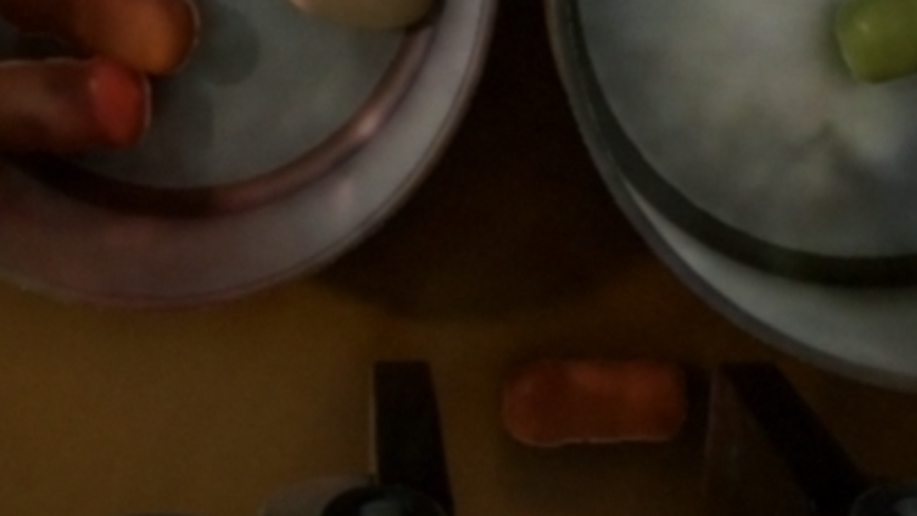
To fit around the orange jelly sweet @ <640, 404>, the fingers should spread 1 cm.
Looking through the camera, the yellow jelly sweet @ <911, 37> is about 15 cm away.
